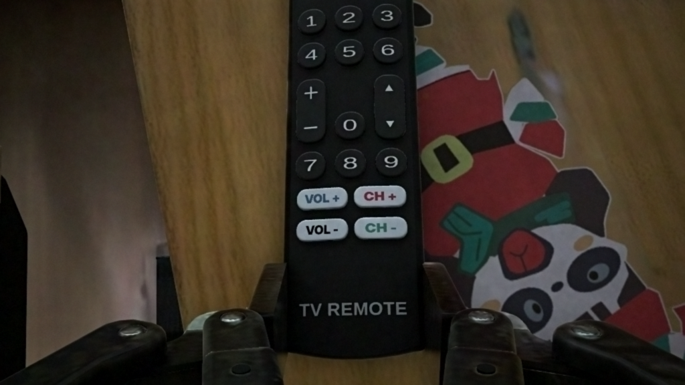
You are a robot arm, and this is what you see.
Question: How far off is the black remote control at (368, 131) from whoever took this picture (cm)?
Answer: 17.5 cm from the camera.

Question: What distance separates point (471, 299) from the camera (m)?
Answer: It's about 0.199 m away.

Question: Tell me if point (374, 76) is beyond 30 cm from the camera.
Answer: nope

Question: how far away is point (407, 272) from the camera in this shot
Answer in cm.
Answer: Approximately 16.3 cm.

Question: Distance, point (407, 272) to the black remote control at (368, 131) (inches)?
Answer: Approximately 1.6 in.

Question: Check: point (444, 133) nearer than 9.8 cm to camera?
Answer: nope

